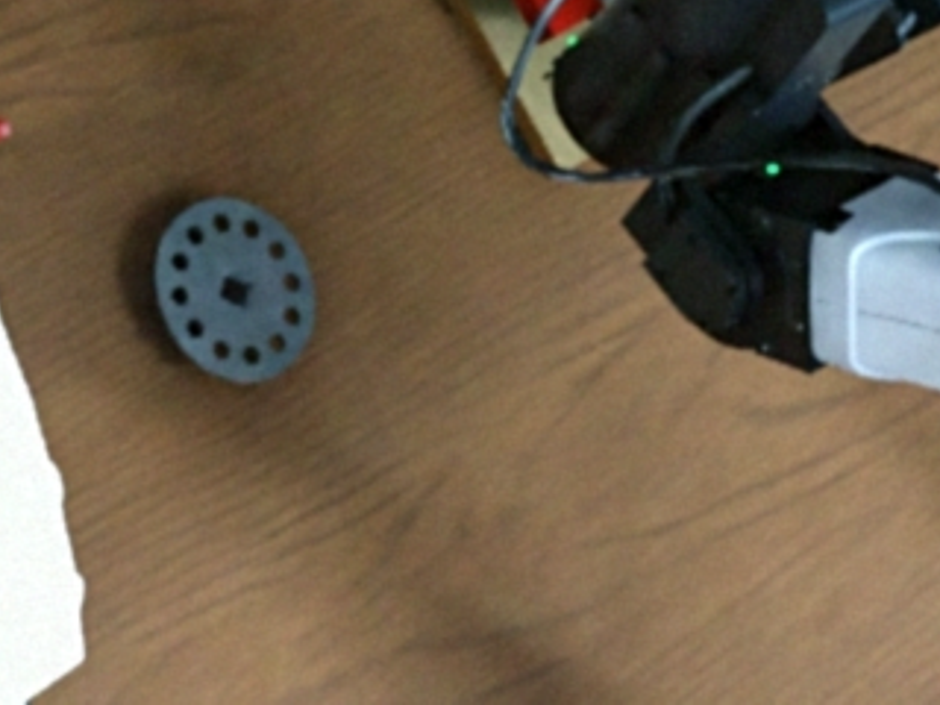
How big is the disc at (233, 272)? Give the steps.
Actual span ≈ 6.9 cm
Opposite edges: (233, 199), (233, 381)
Apparent span = 381 - 199 = 182 px
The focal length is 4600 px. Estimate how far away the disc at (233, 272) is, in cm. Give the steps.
Depth = focal length × actual span / apparent span = 4600 × 6.9 / 182 = 174.4 cm
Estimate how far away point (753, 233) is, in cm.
153.4
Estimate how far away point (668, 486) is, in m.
1.797
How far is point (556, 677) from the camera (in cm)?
173.7
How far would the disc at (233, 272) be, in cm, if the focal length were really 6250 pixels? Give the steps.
Depth = focal length × actual span / apparent span = 6250 × 6.9 / 182 = 237.0 cm
